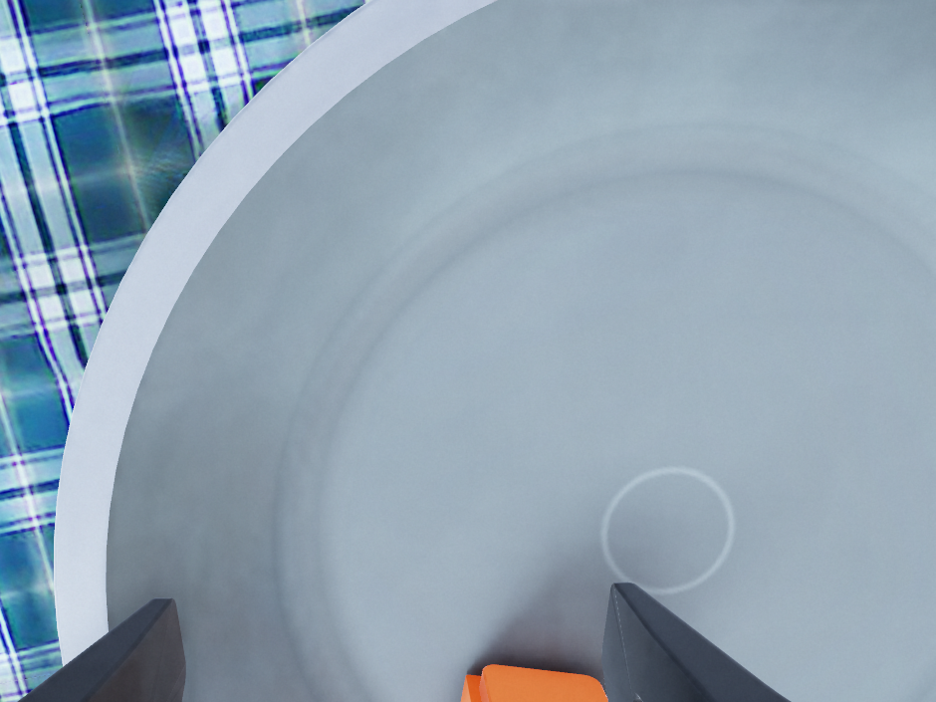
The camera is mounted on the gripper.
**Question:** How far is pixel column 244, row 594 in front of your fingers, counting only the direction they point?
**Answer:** 42 millimetres

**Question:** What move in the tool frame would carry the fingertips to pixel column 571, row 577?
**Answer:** 37 millimetres to the right, 38 millimetres down, 54 millimetres forward

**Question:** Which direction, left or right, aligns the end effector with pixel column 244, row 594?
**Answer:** Left

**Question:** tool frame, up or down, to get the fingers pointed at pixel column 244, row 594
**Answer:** Down

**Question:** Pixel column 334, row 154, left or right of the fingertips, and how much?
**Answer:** 9 millimetres to the left

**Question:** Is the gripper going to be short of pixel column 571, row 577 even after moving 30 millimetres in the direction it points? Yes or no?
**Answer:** Yes

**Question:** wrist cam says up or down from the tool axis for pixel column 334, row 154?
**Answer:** Up

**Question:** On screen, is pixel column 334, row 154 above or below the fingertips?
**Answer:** Above

